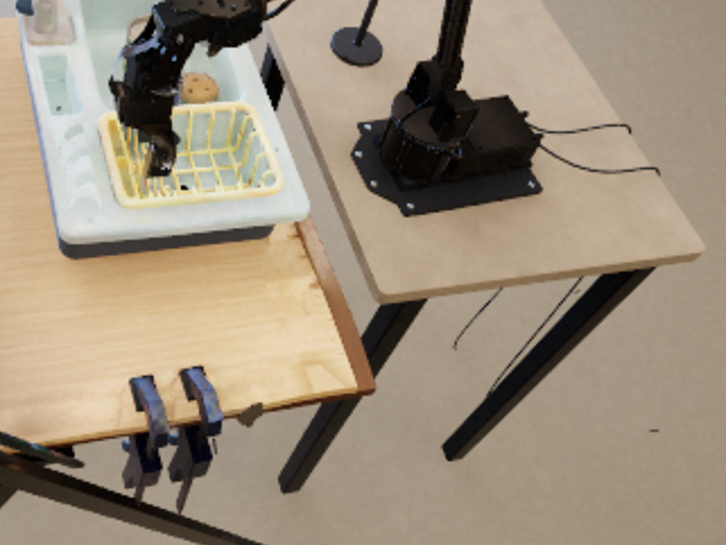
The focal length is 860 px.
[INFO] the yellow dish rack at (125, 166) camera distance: 0.877m
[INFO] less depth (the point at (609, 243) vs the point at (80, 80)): The point at (80, 80)
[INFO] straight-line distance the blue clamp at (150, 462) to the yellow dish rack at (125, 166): 0.306m
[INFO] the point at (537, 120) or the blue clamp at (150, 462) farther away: The point at (537, 120)
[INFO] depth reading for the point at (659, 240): 1.189m
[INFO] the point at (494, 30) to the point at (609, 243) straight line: 0.400m
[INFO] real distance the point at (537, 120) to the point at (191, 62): 0.496m
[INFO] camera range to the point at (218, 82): 1.055m
